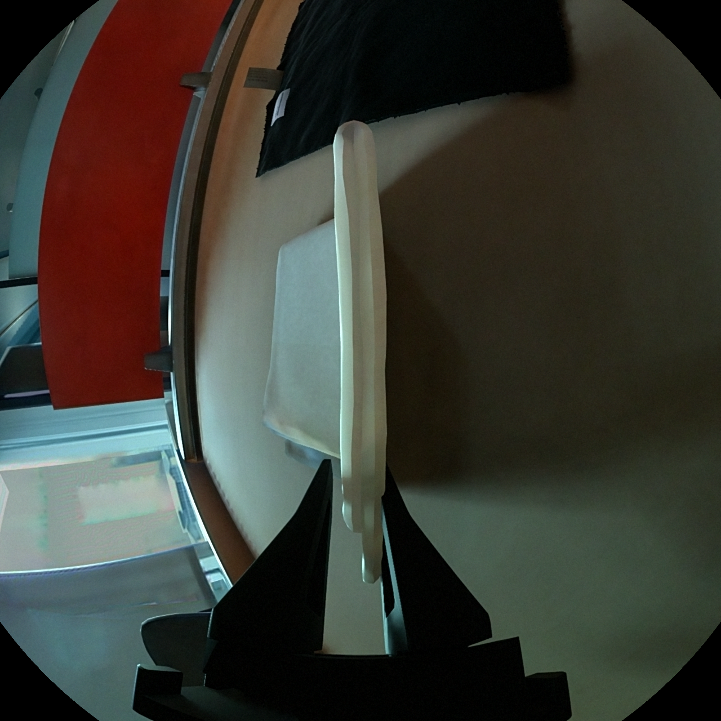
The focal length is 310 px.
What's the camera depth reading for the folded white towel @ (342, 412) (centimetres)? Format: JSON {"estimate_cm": 9.5}
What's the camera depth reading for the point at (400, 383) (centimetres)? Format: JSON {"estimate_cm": 16.0}
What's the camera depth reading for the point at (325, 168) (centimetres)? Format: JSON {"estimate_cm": 19.4}
